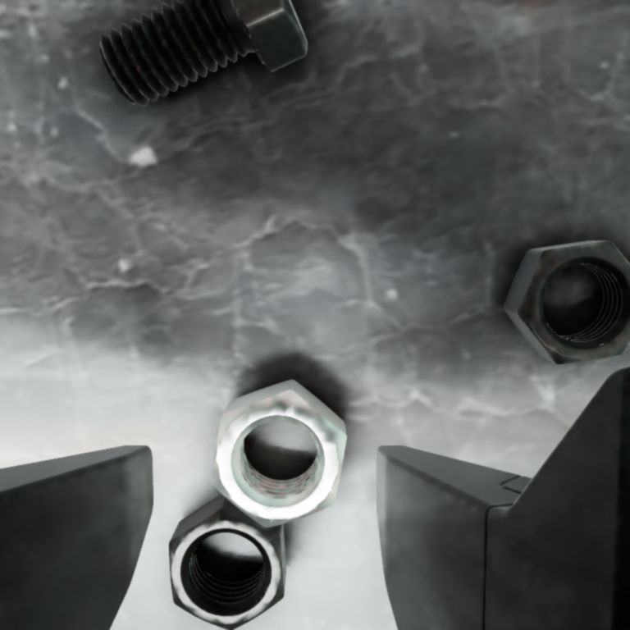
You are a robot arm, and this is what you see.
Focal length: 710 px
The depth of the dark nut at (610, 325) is 12.9 cm.
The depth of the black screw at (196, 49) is 11.9 cm.
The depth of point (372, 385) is 13.9 cm.
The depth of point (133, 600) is 14.4 cm.
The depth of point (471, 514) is 6.3 cm.
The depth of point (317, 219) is 13.6 cm.
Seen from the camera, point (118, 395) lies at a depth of 14.0 cm.
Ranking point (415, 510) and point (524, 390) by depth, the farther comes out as point (524, 390).
